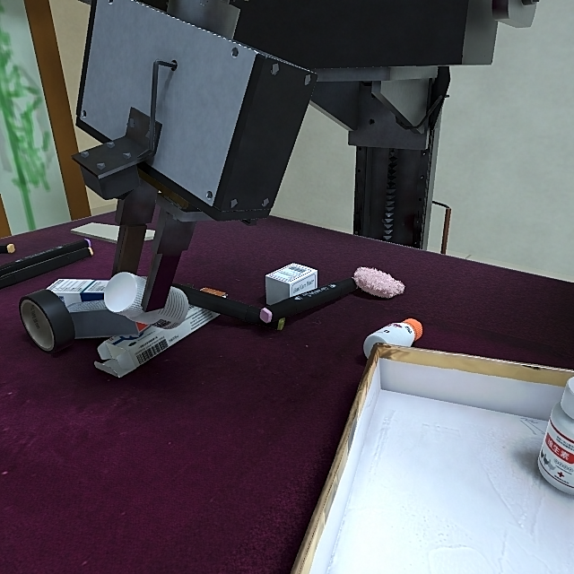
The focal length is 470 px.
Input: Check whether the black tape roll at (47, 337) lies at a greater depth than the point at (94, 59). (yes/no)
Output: Yes
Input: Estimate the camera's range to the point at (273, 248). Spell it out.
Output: Sixty-seven centimetres
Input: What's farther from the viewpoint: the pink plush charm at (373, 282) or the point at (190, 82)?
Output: The pink plush charm at (373, 282)
